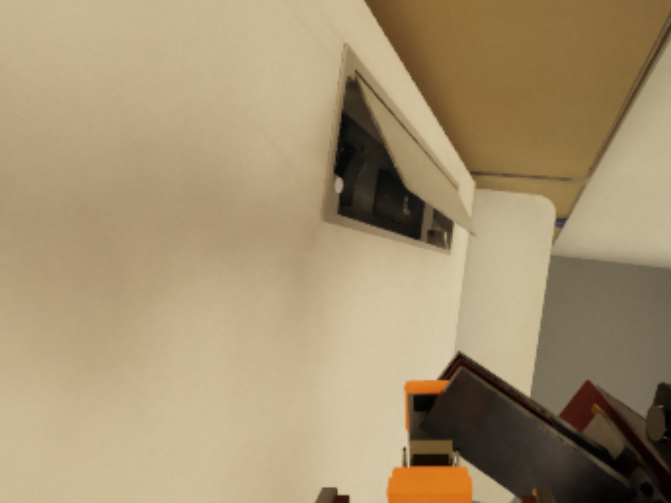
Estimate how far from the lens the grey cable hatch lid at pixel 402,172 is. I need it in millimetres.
327 millimeters
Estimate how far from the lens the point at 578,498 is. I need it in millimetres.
119 millimeters
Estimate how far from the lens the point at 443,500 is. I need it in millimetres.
96 millimeters
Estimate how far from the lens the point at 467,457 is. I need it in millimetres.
129 millimeters
